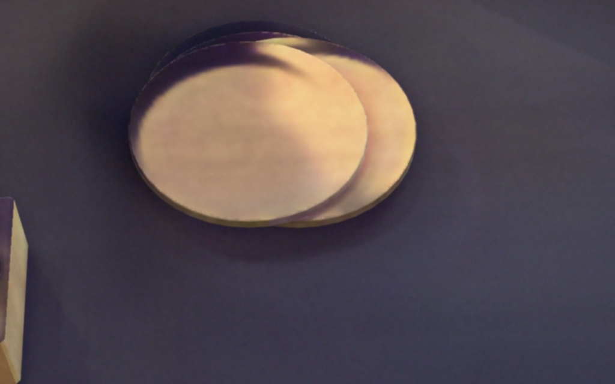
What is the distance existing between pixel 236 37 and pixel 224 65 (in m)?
0.020

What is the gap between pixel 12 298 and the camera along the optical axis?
249mm

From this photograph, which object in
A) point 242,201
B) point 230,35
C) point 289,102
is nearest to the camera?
point 242,201

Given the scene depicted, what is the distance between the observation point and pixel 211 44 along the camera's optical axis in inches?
12.54

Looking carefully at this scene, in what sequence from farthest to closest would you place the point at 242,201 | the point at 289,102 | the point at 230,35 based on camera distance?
the point at 230,35 > the point at 289,102 > the point at 242,201

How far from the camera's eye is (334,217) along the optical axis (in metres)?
0.277

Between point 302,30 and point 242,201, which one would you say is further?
point 302,30

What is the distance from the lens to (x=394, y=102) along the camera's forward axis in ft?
0.993

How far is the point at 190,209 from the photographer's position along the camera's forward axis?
27.2 centimetres

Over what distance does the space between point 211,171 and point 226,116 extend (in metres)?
0.021

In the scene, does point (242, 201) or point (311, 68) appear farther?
point (311, 68)

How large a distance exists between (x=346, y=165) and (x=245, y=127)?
31mm

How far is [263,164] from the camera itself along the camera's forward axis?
28.2cm

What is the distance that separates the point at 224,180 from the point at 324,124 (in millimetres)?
35

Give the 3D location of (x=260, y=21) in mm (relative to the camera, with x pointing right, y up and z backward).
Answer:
(-15, 54, -330)

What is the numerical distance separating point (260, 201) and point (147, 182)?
31mm

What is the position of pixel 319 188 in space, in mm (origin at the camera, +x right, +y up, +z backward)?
(3, 1, -278)

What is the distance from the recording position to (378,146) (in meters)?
0.292

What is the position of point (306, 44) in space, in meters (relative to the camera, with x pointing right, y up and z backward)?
(0.000, 0.045, -0.316)

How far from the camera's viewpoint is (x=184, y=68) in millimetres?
303

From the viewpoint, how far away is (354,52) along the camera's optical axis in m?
0.314
